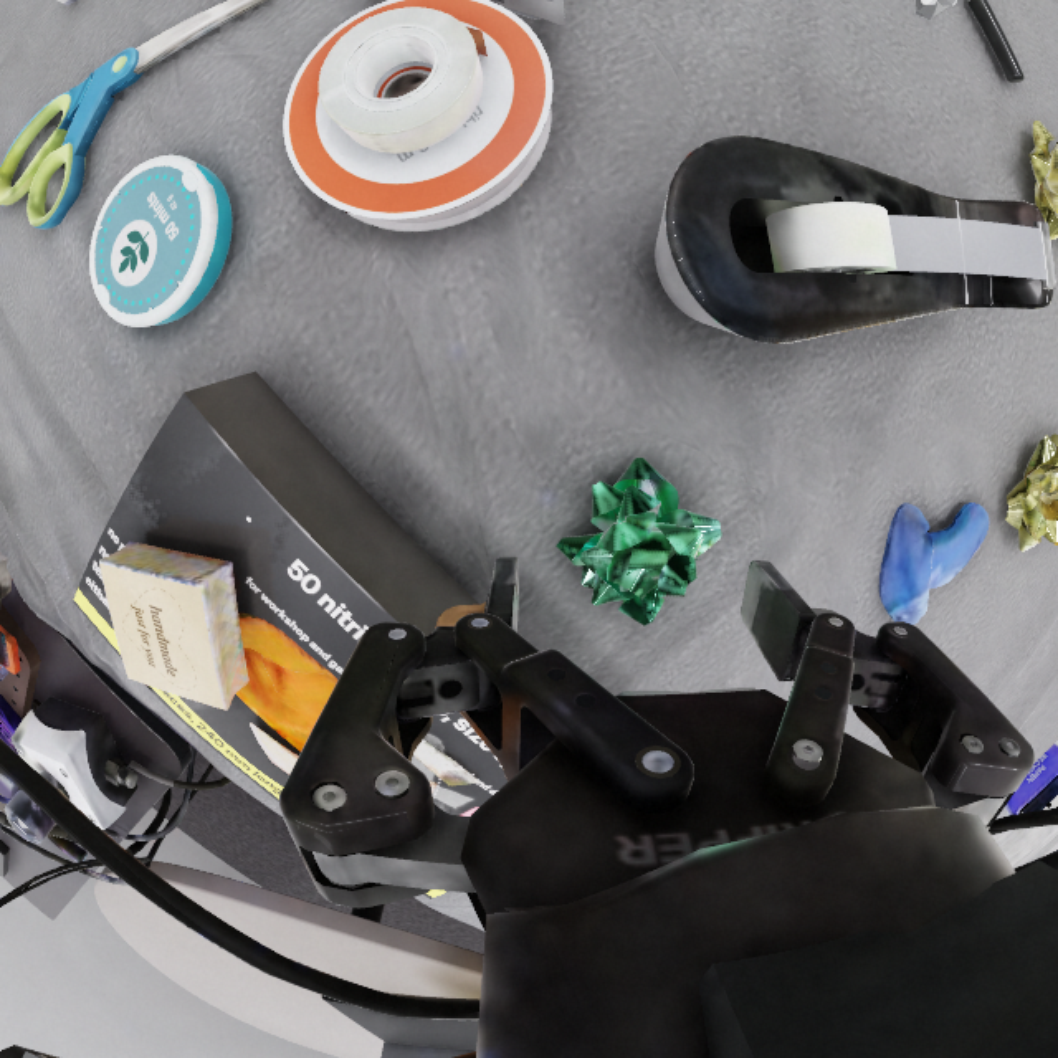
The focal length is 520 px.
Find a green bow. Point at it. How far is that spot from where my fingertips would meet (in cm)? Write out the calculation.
Where the fingertips would meet: at (632, 574), depth ≈ 17.2 cm
Green bow: at (633, 514), depth ≈ 18.8 cm
Ahead = object depth - fingertip depth = 18.8 - 17.2 = 1.6 cm
Right of the fingertips ≈ 0.4 cm
Down from the fingertips ≈ -2.0 cm
Straight-line distance = sqrt(ahead^2 + right^2 + down^2) = sqrt(1.6^2 + 0.4^2 + (-2.0)^2) = 2.6 cm
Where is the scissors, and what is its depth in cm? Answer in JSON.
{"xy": [83, 141], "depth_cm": 14.2}
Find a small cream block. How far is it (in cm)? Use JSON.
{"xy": [184, 617], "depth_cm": 14.4}
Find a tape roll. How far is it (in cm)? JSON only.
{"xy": [352, 73], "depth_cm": 11.7}
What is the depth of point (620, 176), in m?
0.167
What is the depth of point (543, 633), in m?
0.235
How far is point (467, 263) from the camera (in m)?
0.181
